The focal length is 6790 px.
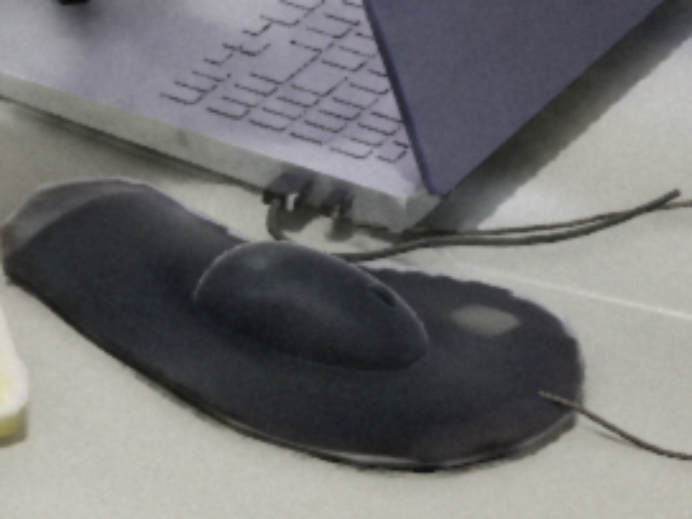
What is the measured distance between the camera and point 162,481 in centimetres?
250.8

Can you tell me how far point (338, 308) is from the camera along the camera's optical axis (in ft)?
8.547

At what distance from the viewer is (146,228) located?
8.718 ft

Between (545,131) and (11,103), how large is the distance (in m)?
0.236

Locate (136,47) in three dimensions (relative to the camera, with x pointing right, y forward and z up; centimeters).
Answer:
(-8.7, 281.4, 8.8)

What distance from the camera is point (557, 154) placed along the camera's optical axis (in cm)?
284.6

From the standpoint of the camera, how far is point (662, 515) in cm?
256.6

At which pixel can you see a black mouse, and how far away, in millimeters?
(246, 287), 2613 millimeters

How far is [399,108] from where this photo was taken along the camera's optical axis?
2705mm

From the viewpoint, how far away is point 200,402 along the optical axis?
2558 millimetres

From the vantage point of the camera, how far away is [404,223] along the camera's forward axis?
107.44 inches

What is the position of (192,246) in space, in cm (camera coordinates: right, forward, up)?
(-6.0, 266.4, 0.5)
